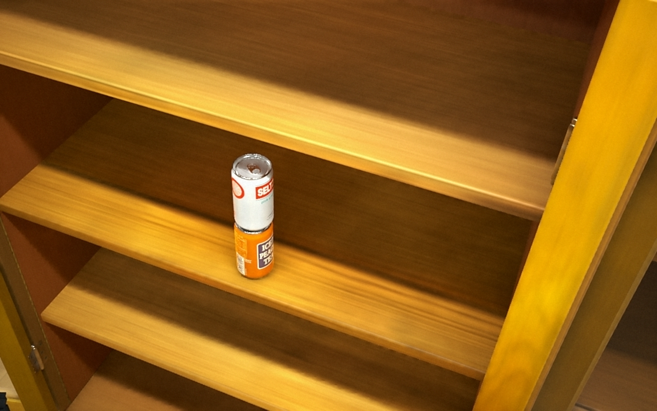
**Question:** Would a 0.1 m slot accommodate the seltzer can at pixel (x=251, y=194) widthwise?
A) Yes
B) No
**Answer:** A

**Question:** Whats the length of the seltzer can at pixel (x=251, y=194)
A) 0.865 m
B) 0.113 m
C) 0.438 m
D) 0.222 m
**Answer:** B

